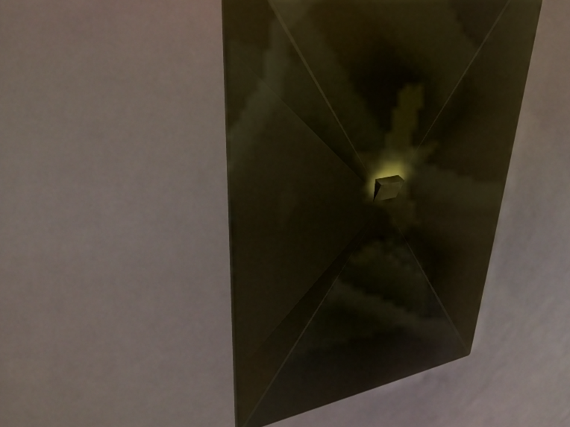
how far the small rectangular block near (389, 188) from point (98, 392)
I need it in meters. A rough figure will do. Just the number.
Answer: 0.08
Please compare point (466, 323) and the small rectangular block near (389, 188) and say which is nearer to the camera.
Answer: small rectangular block near (389, 188)
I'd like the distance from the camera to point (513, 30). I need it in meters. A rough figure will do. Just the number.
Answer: 0.14
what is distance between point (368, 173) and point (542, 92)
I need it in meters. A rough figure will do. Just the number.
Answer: 0.05
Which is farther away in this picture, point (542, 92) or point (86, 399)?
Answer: point (542, 92)
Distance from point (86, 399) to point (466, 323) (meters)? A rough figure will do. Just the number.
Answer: 0.11
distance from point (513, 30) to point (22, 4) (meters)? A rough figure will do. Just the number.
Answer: 0.11
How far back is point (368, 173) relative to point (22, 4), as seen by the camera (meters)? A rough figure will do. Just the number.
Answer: 0.04
